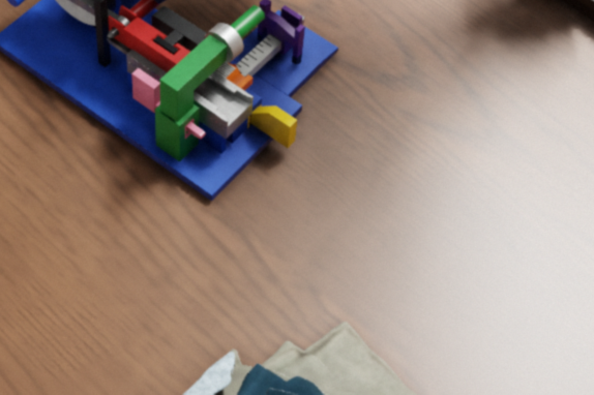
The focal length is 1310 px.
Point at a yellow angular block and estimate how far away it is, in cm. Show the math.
Pixel: (287, 124)
Endpoints: (255, 109), (295, 136)
Size in the image = √((295 − 255)² + (136 − 109)²) = 48 px
True size ≈ 4.0 cm
Depth = focal length × true size ÷ size in the image = 1310 × 4.0 ÷ 48 = 109.2 cm
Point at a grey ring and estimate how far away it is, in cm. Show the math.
Pixel: (236, 41)
Endpoints: (213, 27), (237, 55)
Size in the image = √((237 − 213)² + (55 − 27)²) = 37 px
True size ≈ 3.0 cm
Depth = focal length × true size ÷ size in the image = 1310 × 3.0 ÷ 37 = 106.2 cm
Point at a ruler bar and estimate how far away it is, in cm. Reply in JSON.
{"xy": [254, 63], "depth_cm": 111.7}
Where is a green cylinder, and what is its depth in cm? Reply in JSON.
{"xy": [247, 22], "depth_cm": 106.1}
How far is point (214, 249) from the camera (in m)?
1.04
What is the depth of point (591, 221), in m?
1.08
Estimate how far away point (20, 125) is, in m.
1.10
